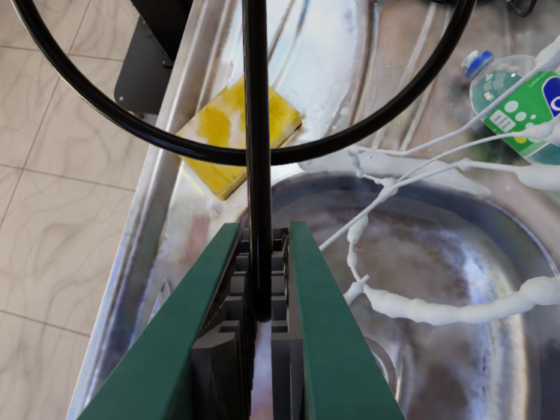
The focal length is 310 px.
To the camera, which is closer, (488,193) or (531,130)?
(531,130)

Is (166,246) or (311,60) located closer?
(166,246)

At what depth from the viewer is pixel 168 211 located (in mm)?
313

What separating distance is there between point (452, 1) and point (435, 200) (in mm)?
205

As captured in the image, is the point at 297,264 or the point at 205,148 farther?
the point at 205,148

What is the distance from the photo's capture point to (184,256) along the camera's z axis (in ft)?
0.986

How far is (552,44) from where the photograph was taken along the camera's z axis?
0.159 m

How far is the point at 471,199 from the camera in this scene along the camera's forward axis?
28.9 centimetres

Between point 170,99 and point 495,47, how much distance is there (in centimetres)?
33.2

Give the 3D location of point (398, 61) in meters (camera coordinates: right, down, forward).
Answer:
(0.120, -0.151, 0.320)

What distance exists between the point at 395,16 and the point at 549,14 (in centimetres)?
14.8

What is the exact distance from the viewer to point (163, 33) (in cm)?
80.2

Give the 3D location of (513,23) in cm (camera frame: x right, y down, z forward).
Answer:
(23.3, -18.6, 31.3)

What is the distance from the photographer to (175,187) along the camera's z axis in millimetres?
318

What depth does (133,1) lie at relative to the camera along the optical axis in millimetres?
717

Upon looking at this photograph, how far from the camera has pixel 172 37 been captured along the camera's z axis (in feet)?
2.661

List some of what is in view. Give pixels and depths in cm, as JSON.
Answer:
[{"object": "black wire stove rack", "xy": [259, 295], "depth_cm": 5.6}, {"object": "stainless sink bowl", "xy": [494, 213], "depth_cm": 28.5}]

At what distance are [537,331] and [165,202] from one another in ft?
1.210
